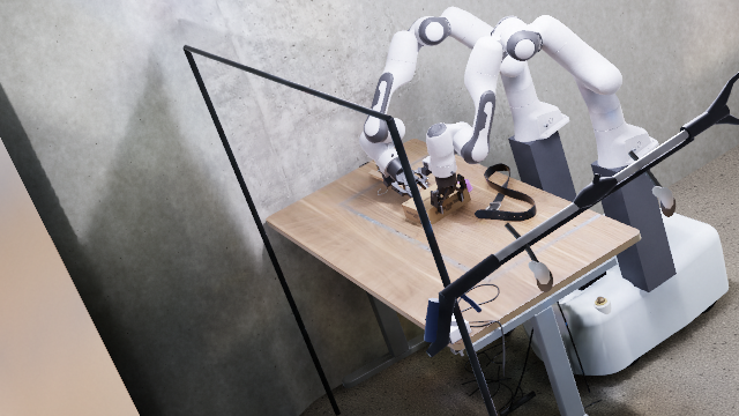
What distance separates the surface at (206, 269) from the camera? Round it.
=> about 4.8 m
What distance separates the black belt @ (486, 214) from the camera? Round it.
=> about 4.3 m
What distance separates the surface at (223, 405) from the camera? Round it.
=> about 5.0 m
